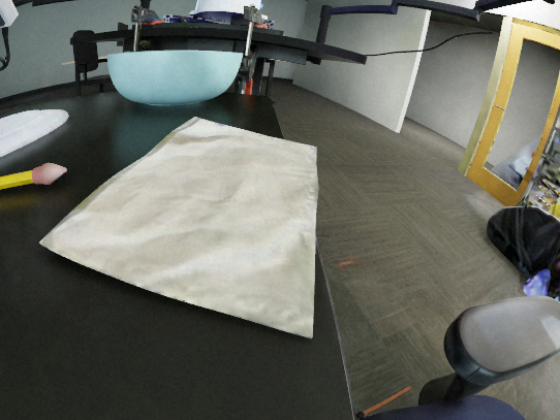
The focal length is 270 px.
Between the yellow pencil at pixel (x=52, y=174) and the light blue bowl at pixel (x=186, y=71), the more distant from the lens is the light blue bowl.
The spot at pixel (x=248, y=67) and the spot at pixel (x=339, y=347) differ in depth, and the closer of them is the spot at pixel (x=339, y=347).
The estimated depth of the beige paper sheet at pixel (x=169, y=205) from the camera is 4.4 inches.
